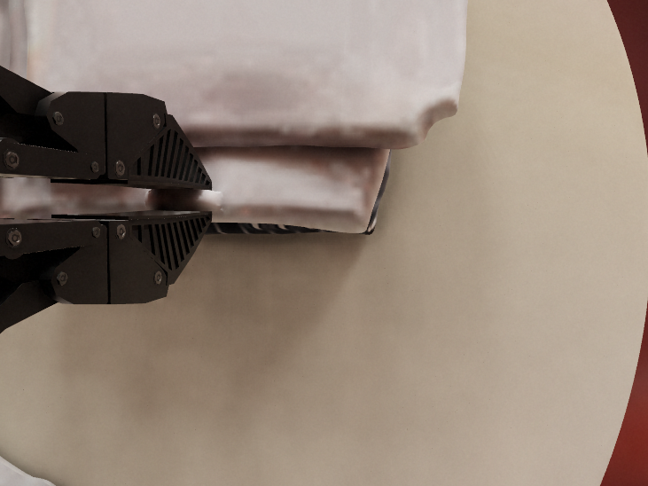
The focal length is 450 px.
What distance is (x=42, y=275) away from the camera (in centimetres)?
11.1

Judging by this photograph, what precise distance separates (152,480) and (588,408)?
25.0 cm

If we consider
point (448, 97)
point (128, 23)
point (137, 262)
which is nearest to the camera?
point (137, 262)

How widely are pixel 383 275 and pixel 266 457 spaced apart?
0.12m

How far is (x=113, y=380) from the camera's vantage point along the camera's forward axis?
0.899 feet

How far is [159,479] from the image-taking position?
0.865 ft

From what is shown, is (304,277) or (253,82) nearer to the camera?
(253,82)

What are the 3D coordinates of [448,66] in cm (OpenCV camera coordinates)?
(5.3, -7.4, 18.4)

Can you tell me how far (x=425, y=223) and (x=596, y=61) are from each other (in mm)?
155

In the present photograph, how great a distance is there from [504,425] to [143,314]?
22.0cm

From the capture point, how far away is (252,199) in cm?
20.5

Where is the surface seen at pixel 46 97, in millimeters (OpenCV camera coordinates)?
(-65, -35, 111)

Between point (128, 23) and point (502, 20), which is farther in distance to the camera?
point (502, 20)

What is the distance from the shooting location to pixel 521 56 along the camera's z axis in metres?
0.28

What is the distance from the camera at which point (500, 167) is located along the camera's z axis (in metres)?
0.27

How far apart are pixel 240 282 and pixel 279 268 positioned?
0.081ft

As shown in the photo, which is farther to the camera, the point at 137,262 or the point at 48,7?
the point at 48,7

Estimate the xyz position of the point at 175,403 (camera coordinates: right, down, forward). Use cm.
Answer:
(-8.4, 9.2, 26.9)

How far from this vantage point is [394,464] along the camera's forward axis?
0.25 metres

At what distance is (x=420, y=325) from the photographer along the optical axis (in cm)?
26.3

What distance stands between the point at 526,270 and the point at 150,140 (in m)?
0.21

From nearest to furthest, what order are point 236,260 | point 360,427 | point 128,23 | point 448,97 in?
1. point 448,97
2. point 128,23
3. point 360,427
4. point 236,260

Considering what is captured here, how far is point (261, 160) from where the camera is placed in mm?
207
